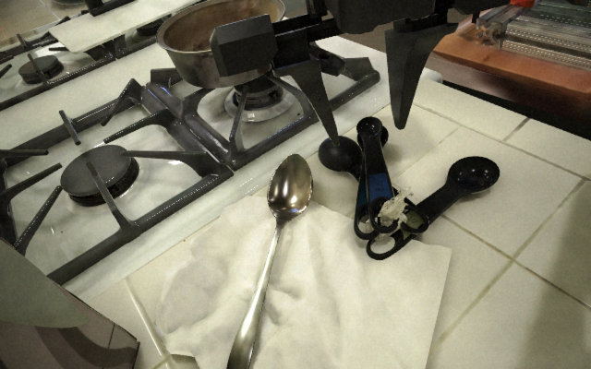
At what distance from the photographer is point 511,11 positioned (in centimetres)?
51.9

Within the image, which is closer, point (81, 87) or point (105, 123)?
point (105, 123)

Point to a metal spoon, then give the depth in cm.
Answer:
(281, 194), 30.5 cm

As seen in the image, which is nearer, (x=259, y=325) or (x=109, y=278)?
(x=259, y=325)

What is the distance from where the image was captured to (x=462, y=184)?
0.29m

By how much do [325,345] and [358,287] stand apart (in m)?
0.04

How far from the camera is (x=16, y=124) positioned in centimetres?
49.7

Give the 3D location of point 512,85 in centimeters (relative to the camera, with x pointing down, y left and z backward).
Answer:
(-13.5, -29.5, -46.5)

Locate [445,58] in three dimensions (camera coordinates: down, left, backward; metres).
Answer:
(-0.194, -0.230, -0.526)

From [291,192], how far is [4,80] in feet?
2.34

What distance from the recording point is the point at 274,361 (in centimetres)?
20.6

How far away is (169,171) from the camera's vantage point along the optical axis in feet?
1.36

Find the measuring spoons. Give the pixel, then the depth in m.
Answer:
[479,174], 0.295 m

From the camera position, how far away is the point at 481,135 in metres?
0.34

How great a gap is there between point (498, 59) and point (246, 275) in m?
0.49

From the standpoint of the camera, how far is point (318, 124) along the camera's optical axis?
0.39 m

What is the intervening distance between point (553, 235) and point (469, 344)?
0.11m

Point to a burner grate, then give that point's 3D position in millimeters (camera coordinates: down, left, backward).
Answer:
[228, 151], at (-35, 72, -370)

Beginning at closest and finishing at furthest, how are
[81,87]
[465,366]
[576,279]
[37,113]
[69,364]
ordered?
[69,364] → [465,366] → [576,279] → [37,113] → [81,87]

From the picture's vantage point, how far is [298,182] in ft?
1.01
